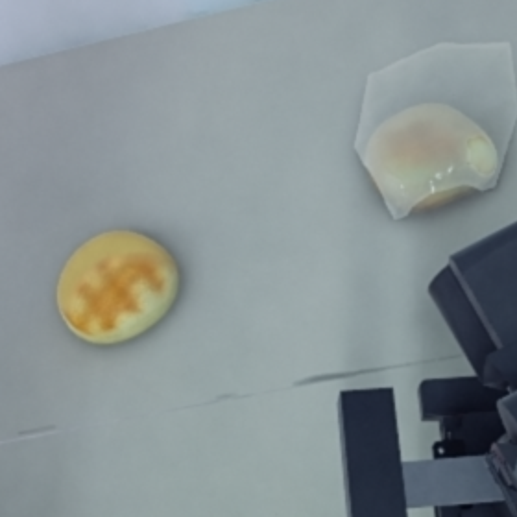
Along the camera's viewing axis, the pale bun at <436, 128> is 65 cm out.
The real width of the pale bun at <436, 128> is roughly 14 cm.
